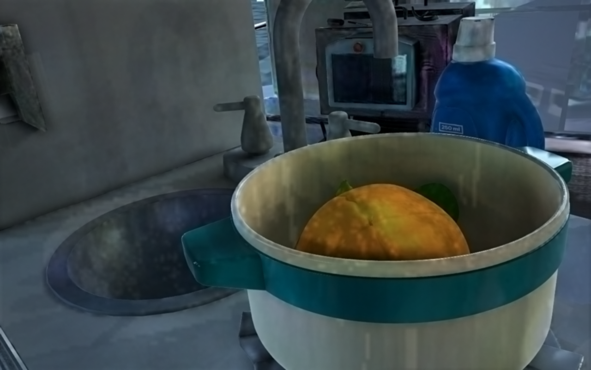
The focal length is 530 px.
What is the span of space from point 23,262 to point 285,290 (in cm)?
26.0

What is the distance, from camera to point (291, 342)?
178mm

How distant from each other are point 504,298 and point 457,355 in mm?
23

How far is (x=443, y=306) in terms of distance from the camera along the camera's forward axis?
0.496ft

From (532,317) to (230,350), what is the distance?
14.1cm

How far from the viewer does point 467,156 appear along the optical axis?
0.243m

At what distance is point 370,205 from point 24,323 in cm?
22.1

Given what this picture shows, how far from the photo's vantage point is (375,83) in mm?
1723

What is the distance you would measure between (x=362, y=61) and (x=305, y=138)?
136.4cm

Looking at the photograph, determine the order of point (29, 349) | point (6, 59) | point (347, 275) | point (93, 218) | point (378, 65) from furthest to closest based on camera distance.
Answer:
1. point (378, 65)
2. point (93, 218)
3. point (6, 59)
4. point (29, 349)
5. point (347, 275)

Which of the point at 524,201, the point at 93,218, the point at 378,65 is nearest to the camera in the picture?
the point at 524,201

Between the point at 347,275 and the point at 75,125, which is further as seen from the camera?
the point at 75,125

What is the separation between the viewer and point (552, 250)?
0.535 feet

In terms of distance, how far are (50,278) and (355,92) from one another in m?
1.525

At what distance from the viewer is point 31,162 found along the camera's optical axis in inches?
16.06

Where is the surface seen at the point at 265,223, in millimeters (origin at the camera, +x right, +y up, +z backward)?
(-13, -17, -239)

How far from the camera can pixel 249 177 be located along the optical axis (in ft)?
0.734

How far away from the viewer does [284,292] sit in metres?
0.168

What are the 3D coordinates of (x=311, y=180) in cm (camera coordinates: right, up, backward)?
(0.8, 0.2, -25.7)

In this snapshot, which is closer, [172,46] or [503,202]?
[503,202]

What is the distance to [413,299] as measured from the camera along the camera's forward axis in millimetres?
150

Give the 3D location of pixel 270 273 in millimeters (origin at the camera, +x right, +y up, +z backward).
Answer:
(-8, -28, -170)

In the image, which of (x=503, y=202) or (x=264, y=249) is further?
(x=503, y=202)
